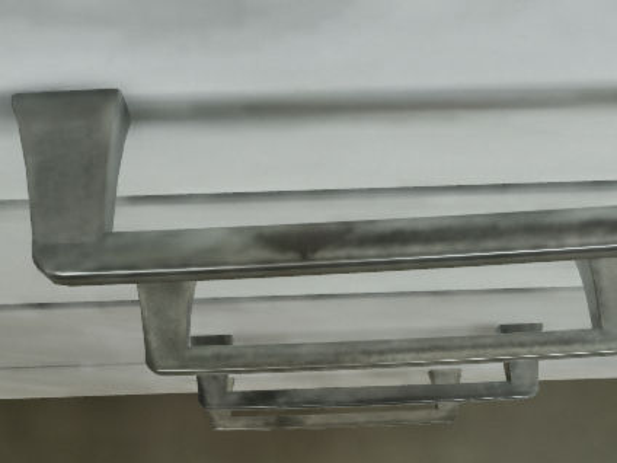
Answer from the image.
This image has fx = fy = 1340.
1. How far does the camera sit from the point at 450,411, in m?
approx. 0.768 m
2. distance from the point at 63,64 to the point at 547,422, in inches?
approx. 32.8 in
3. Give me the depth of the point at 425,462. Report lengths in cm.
approx. 98.6 cm
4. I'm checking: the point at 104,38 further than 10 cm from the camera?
yes
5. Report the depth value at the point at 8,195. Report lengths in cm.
approx. 29.4 cm
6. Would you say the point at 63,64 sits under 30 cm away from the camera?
yes
